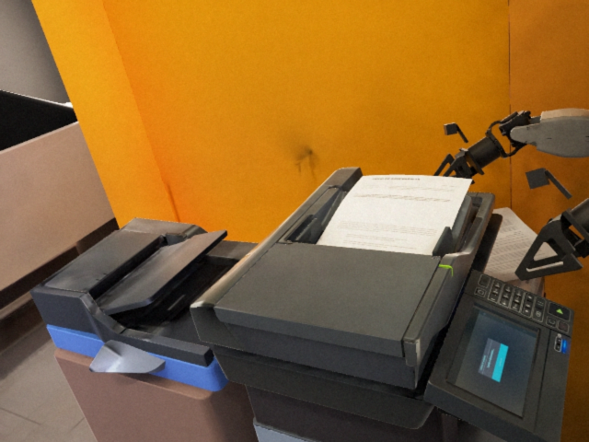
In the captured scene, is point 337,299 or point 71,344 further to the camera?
point 71,344

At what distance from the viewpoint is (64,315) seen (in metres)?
1.04

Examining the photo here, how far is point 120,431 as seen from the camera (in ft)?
3.63

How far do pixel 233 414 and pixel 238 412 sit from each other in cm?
1.7

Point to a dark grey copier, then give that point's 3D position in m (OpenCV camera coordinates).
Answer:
(488, 364), at (0.235, 0.174, 0.634)

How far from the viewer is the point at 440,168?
1268mm

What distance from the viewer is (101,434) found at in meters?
1.16

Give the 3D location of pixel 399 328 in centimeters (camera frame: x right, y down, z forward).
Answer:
(12.1, 12.3, 60.2)

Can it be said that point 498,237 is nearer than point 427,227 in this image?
No

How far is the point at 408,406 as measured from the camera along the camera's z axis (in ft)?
2.08

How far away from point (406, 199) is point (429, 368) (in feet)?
1.09

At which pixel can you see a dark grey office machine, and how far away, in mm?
[380,308], 641 mm

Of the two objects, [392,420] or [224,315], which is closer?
[392,420]

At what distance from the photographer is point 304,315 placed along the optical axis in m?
0.66

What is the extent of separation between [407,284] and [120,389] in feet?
2.10

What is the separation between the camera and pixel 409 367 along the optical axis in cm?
60.3

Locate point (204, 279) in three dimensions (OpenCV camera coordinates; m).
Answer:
(-0.189, 0.123, 1.103)

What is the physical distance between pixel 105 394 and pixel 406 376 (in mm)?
700

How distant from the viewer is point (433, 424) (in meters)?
0.69
